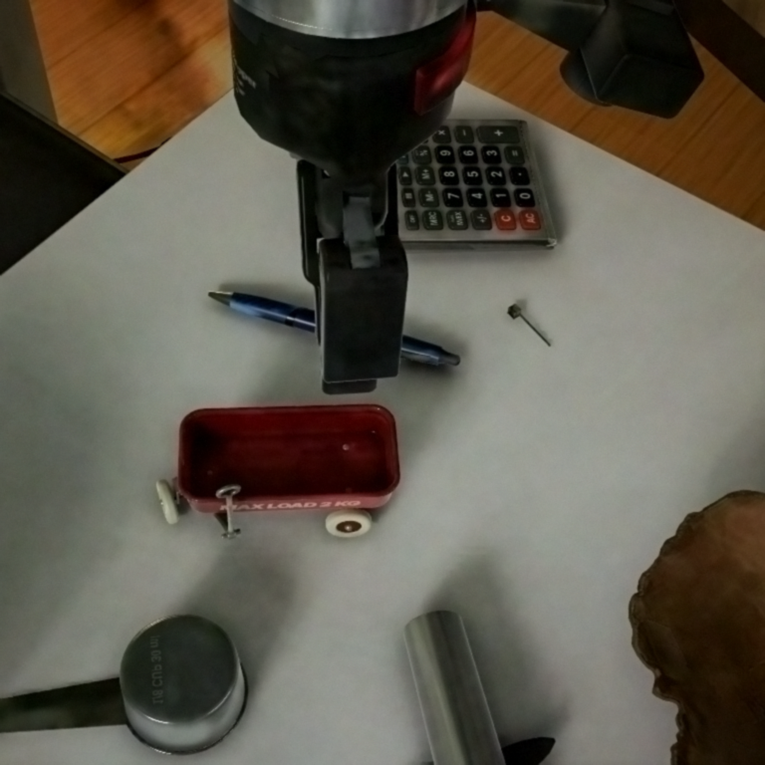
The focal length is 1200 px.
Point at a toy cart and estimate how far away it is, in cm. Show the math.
Position in the image: (258, 470)
Edges: (177, 475), (399, 469)
Apparent span = sqrt((399 - 177)^2 + (475 - 469)^2) = 222 px
True span ≈ 10.1 cm
Distance from the camera = focal length * true span / apparent span = 1200 * 10.1 / 222 = 54.6 cm
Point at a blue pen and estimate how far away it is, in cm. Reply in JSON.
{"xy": [256, 304], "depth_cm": 64.3}
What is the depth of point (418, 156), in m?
0.71
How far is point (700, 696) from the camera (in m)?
0.50
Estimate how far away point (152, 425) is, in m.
0.61
